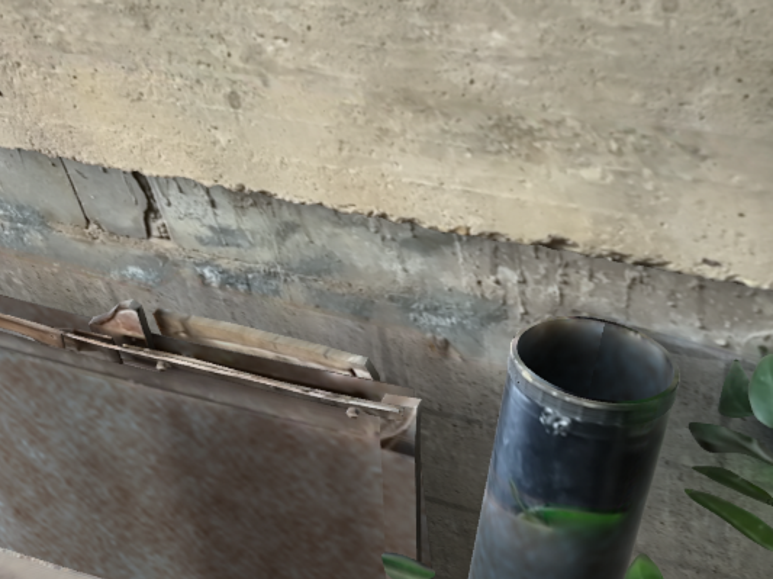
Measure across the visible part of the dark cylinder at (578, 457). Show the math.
Actual size ≈ 16.2 cm
Opposite edges: (494, 442), (655, 471)
Size in pixels = sqrt((655 - 494)^2 + (471 - 442)^2) = 164 px
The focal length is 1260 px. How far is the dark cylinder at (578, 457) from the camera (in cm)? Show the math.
Depth = focal length * actual size / size in pixels = 1260 * 16.2 / 164 = 124.5 cm
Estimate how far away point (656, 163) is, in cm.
107.5
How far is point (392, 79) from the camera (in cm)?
113.0
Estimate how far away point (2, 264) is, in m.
1.768
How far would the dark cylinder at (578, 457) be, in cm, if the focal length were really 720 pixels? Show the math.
Depth = focal length * actual size / size in pixels = 720 * 16.2 / 164 = 71.1 cm
